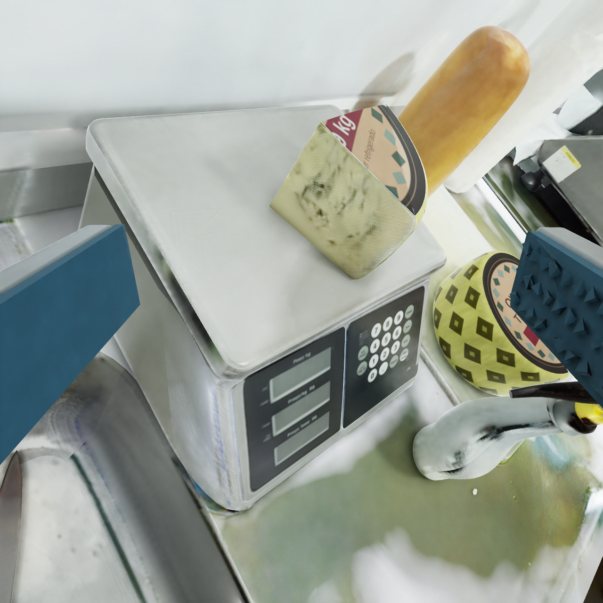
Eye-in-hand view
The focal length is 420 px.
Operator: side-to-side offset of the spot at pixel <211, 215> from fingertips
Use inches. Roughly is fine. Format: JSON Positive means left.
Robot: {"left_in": 3}
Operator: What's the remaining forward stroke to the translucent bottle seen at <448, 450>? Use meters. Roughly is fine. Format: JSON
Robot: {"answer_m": 0.25}
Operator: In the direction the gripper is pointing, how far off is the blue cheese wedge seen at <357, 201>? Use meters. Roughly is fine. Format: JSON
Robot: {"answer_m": 0.23}
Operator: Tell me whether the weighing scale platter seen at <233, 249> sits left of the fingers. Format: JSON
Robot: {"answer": true}
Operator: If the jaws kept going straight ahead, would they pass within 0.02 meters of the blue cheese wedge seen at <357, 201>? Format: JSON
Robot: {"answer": false}
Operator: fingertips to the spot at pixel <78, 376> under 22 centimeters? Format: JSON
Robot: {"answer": false}
